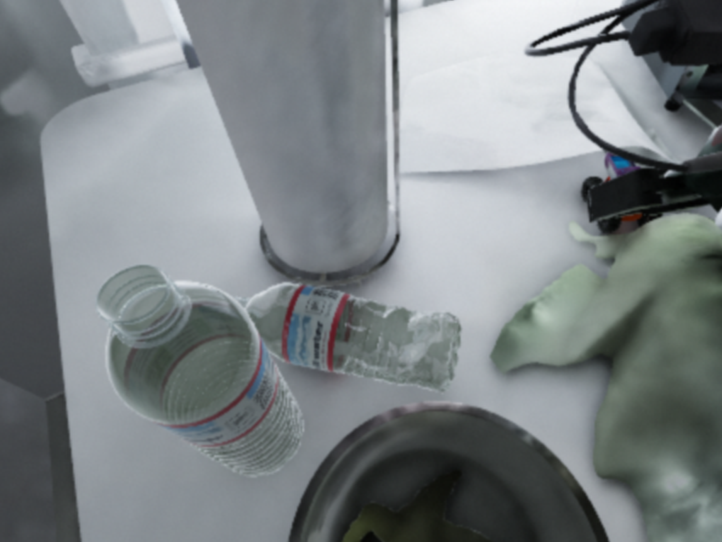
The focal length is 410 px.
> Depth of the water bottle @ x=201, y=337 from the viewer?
6.3in
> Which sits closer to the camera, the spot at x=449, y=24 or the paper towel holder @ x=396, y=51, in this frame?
The paper towel holder @ x=396, y=51
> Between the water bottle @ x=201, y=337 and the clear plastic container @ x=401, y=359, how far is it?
6.6in
